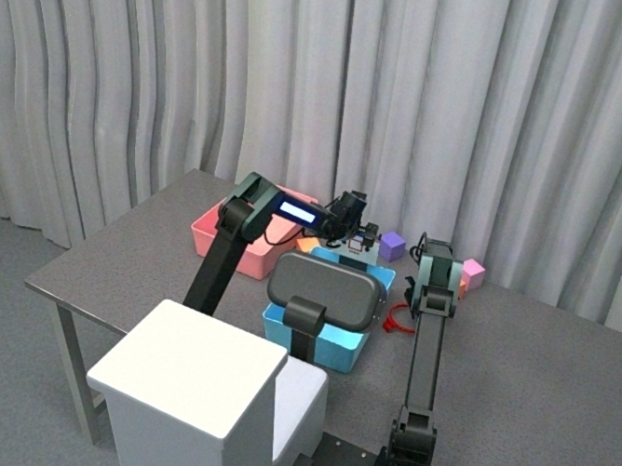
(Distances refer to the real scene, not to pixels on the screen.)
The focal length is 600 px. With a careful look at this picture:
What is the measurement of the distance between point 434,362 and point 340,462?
0.269 metres

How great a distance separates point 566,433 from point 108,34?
1.862 m

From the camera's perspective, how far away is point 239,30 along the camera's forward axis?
1824 millimetres

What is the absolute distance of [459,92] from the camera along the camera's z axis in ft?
5.087

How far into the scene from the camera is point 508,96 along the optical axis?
149.3cm

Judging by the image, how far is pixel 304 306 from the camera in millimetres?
1080

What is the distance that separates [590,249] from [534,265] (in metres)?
0.170

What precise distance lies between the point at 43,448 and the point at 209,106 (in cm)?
130.1

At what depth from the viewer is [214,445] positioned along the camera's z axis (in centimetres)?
66.7

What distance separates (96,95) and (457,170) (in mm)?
1423

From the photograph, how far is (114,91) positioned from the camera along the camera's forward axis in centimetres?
221.9

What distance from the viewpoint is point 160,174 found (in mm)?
2372

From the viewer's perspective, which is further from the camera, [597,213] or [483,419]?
[597,213]

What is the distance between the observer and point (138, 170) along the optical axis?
7.832ft

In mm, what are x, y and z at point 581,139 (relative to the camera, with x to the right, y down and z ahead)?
(688, -239, 1489)

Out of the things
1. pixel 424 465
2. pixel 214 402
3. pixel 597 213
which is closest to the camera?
pixel 214 402

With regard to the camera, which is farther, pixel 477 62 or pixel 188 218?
pixel 188 218

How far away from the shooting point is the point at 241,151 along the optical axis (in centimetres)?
206.6

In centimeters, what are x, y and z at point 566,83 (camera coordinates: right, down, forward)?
(61.3, -36.0, 140.6)

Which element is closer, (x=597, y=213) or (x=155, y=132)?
(x=597, y=213)

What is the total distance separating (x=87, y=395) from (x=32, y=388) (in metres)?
0.449

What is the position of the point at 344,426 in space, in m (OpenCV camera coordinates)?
(0.076, 0.440, 1.372)

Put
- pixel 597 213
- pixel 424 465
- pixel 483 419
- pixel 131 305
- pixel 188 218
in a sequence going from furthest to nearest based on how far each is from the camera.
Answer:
pixel 188 218 > pixel 131 305 > pixel 597 213 > pixel 483 419 > pixel 424 465
